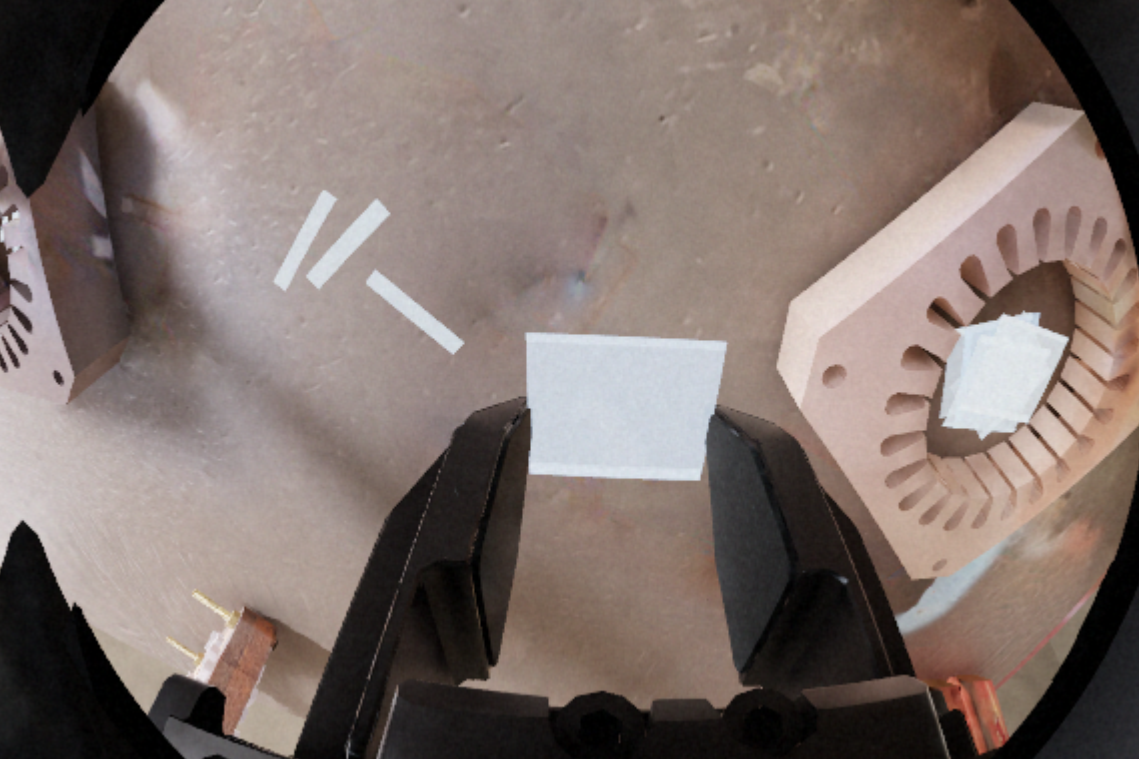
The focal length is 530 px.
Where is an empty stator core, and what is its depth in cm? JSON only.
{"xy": [1029, 191], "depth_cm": 8.2}
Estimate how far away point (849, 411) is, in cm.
12.0
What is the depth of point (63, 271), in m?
0.12
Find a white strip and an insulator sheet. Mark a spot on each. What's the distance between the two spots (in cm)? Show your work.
White strip: pixel (411, 313), depth ≈ 14.1 cm
Insulator sheet: pixel (623, 421), depth ≈ 10.1 cm
Gap in the image plane ≈ 5.8 cm
Depth gap = 14.1 - 10.1 = 4.0 cm
Straight-line distance = sqrt(gap in the image plane^2 + depth gap^2) = sqrt(5.8^2 + 4.0^2) = 7.0 cm
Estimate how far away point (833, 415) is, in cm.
12.1
